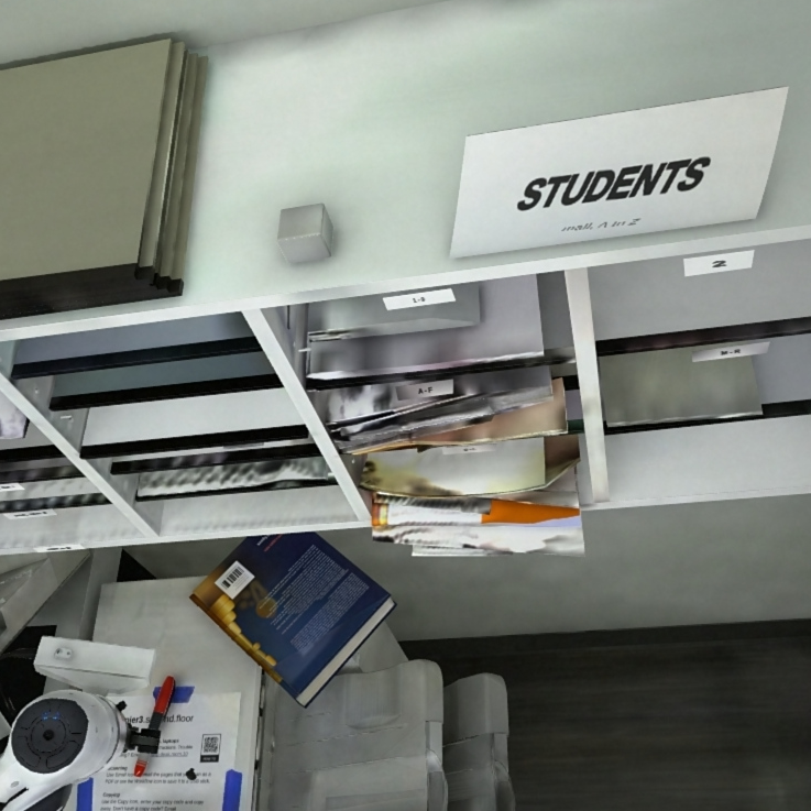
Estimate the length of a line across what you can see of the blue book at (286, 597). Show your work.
True span ≈ 24.1 cm
Endpoints: (233, 550), (352, 655)
Apparent span = sqrt((352 - 233)^2 + (655 - 550)^2) = 159 px
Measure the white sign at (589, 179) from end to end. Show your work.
True span ≈ 21.0 cm
Endpoints: (457, 200), (774, 151)
Apparent span = sqrt((774 - 457)^2 + (200 - 151)^2) = 321 px
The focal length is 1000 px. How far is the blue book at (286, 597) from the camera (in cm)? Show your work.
Distance = focal length * true span / apparent span = 1000 * 24.1 / 159 = 151.6 cm
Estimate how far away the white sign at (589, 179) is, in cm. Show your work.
Distance = focal length * true span / apparent span = 1000 * 21.0 / 321 = 65.4 cm
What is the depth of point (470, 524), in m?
1.03
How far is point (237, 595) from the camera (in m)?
1.46
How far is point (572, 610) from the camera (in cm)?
214.5
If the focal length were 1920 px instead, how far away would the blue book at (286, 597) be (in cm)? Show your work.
Distance = focal length * true span / apparent span = 1920 * 24.1 / 159 = 291.0 cm
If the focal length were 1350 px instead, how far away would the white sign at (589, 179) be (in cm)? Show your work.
Distance = focal length * true span / apparent span = 1350 * 21.0 / 321 = 88.3 cm
